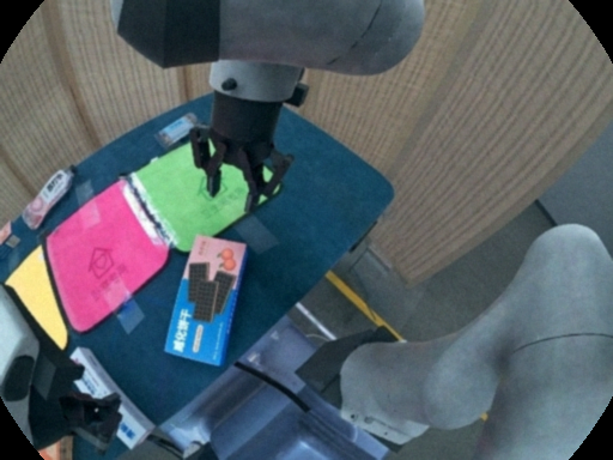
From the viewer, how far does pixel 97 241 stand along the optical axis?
0.385m

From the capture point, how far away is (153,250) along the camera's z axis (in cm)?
41.0

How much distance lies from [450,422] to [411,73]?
0.963 meters

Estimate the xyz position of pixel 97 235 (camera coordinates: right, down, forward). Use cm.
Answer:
(-46.4, 1.2, 39.2)

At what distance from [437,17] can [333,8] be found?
0.842 meters

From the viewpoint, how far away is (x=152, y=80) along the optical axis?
2.667 feet

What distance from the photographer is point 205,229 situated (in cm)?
45.7

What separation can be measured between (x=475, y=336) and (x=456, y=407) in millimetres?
74

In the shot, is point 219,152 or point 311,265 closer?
point 219,152

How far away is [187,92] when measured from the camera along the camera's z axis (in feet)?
3.465

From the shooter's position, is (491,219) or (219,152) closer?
(219,152)

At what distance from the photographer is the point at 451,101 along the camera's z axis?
0.643m

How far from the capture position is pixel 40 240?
0.339 metres

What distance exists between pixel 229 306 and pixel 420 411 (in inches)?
11.97

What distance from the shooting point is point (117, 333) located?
31.6 cm

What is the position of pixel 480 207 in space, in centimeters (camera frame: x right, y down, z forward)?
(66.1, -8.4, 74.4)

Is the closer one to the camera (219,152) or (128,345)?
(219,152)

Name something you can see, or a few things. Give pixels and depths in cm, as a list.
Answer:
- clear drink bottle (41, 205): 33.8 cm
- clear small jar (173, 132): 52.8 cm
- pink mat (107, 237): 39.6 cm
